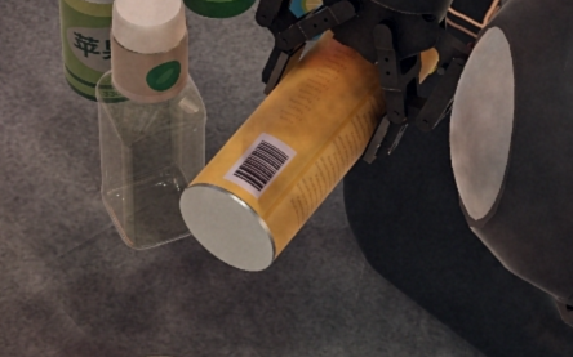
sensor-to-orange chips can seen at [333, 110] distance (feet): 4.3
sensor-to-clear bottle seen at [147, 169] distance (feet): 4.5
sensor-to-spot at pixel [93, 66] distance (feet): 4.8
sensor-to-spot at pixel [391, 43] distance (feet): 4.2
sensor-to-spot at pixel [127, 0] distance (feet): 4.3
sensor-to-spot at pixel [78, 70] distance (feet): 4.9
